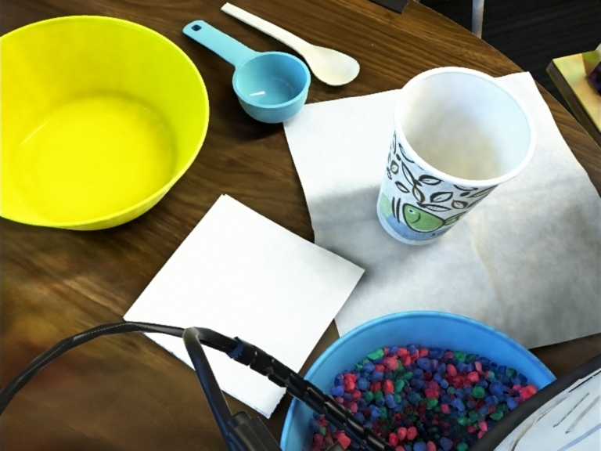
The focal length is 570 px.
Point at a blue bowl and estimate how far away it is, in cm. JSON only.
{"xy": [480, 337], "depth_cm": 34.3}
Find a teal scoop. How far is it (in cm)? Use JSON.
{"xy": [281, 80], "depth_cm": 48.2}
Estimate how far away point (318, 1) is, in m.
0.54
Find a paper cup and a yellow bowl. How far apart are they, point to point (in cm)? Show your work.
Paper cup: pixel (430, 181), depth: about 33.7 cm
Yellow bowl: pixel (84, 144), depth: about 44.1 cm
Offset in the image plane: about 24.9 cm
Depth offset = 44.1 - 33.7 = 10.4 cm
Total distance = sqrt(offset in the image plane^2 + depth offset^2) = sqrt(24.9^2 + 10.4^2) = 27.0 cm
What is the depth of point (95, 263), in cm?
40.4
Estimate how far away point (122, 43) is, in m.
0.43
